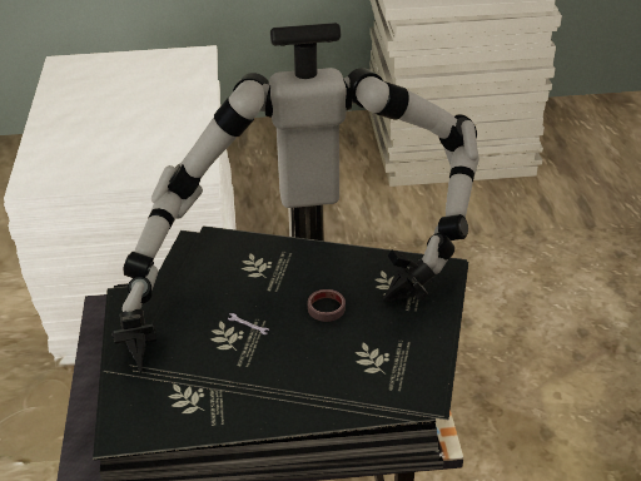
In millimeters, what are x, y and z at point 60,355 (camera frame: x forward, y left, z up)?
(3343, 967, -427)

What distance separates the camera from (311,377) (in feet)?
6.946

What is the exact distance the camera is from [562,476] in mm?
2963

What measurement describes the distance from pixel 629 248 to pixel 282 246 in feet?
6.435

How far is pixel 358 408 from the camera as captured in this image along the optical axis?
6.711 ft

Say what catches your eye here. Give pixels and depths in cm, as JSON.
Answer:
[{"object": "black cardboard sheet", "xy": [220, 282], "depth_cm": 238.3}, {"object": "tape roll", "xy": [333, 293], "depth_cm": 231.3}]

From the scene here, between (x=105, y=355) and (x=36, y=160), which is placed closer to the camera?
(x=105, y=355)

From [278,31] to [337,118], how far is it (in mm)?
280

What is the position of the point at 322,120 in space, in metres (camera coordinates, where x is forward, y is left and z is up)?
(2.392, -0.005, 0.317)

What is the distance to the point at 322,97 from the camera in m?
2.346

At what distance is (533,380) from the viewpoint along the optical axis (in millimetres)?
3288

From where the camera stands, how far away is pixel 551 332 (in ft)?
11.400

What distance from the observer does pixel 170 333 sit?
2236 mm

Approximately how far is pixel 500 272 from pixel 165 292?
1.803 meters

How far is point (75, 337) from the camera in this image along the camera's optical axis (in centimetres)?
328.3

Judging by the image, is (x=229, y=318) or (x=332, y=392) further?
(x=229, y=318)

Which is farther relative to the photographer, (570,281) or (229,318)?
(570,281)

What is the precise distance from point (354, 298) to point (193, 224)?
920 mm
